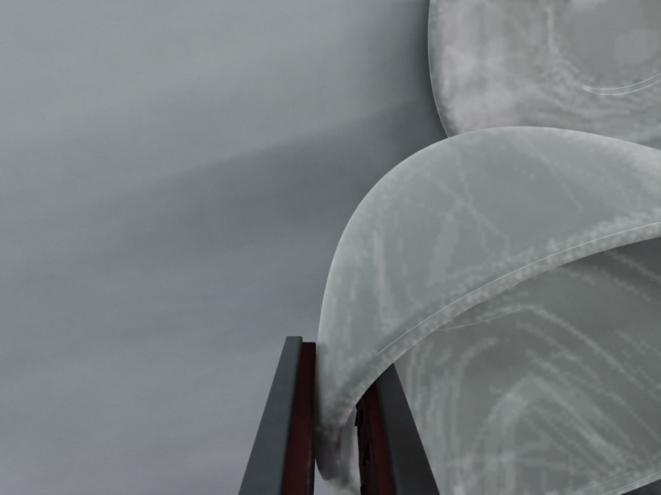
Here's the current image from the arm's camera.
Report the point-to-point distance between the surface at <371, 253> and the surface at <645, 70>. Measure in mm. around 139 millimeters
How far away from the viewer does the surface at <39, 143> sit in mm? around 137 millimeters
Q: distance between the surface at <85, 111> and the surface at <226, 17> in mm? around 55 millimeters
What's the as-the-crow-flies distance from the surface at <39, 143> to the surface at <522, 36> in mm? around 159 millimeters
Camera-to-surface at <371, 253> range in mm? around 73 millimeters
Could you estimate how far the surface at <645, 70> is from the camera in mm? around 144 millimeters
